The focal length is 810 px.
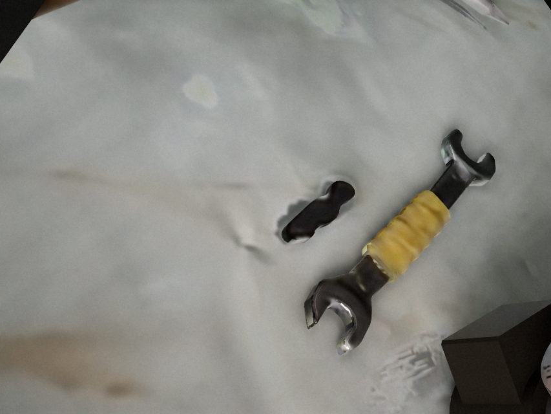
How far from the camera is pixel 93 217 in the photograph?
176mm

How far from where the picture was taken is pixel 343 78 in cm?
24.8

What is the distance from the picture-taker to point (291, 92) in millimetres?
232

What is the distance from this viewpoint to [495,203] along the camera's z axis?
0.839ft

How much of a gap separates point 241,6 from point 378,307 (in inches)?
3.90

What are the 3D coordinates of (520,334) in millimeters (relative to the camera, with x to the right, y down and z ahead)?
(55, 28, 179)

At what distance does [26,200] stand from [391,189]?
0.349 ft

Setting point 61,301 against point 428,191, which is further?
point 428,191

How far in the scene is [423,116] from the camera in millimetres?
260

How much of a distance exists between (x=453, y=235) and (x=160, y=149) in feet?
0.303

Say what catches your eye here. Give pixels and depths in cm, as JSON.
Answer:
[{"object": "spanner", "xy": [351, 301], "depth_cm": 19.5}]

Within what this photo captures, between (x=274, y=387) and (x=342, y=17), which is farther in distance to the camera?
(x=342, y=17)

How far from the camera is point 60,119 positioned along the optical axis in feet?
0.607

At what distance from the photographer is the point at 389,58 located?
0.267 m

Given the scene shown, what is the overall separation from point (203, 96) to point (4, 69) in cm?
5.2

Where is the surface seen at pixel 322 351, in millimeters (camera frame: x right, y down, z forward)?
(11, 34, 190)

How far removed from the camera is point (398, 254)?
0.211 meters

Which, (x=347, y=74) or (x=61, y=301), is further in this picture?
(x=347, y=74)
